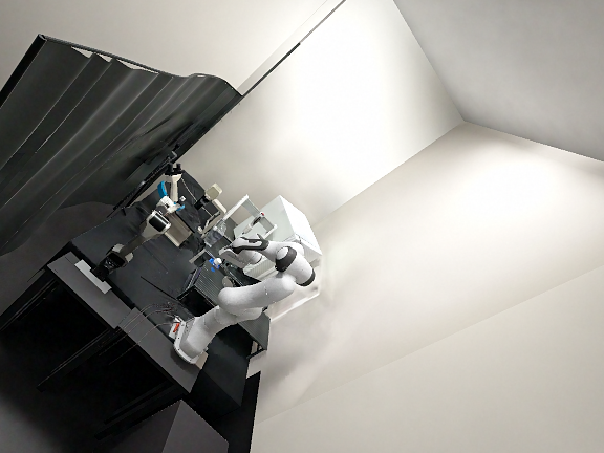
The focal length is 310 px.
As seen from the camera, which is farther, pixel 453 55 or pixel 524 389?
pixel 453 55

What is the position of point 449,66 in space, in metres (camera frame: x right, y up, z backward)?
(0.893, 0.990, -2.050)

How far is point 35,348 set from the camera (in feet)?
5.157

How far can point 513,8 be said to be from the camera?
1233 mm

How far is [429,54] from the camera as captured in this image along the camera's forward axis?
2192 millimetres

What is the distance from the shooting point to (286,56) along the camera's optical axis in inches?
86.71

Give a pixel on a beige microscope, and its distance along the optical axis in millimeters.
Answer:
(176,234), 1891 millimeters

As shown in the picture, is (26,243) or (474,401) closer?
(474,401)

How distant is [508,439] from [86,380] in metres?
1.994

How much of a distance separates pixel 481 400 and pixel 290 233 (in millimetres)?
1238

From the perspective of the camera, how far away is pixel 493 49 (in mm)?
1518

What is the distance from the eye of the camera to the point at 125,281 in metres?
1.432

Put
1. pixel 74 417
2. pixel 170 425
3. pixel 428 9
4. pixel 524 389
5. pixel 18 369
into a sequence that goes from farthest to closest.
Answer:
pixel 428 9, pixel 74 417, pixel 18 369, pixel 170 425, pixel 524 389

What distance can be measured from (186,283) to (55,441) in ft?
3.174

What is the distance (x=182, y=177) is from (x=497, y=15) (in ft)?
6.964

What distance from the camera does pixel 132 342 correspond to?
4.302ft

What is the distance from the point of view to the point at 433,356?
1.183 metres

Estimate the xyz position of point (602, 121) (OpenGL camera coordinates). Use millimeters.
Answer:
(1054, 374, -1231)
